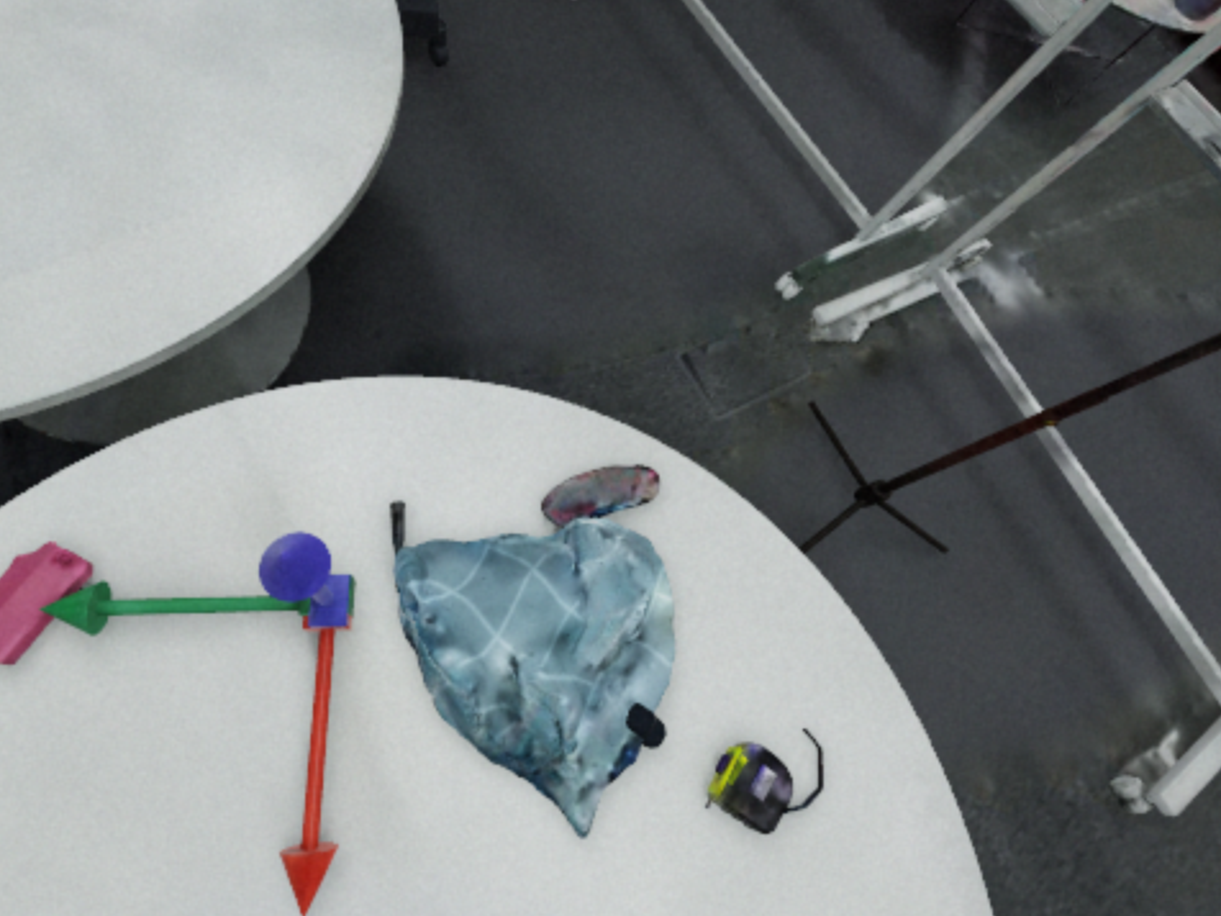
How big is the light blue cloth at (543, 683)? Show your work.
Real span ≈ 24.8 cm
Endpoints: (431, 700), (671, 665)
Span in the image = √((671 - 431)² + (700 - 665)²) = 243 px
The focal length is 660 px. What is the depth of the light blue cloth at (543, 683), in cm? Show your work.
Distance from the camera = focal length · real span / span in the image = 660 · 24.8 / 243 = 67.4 cm
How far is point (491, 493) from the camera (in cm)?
75.6
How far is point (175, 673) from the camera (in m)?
0.63
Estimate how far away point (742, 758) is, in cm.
66.3
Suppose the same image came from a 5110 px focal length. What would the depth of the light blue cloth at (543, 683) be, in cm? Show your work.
Distance from the camera = focal length · real span / span in the image = 5110 · 24.8 / 243 = 521.5 cm
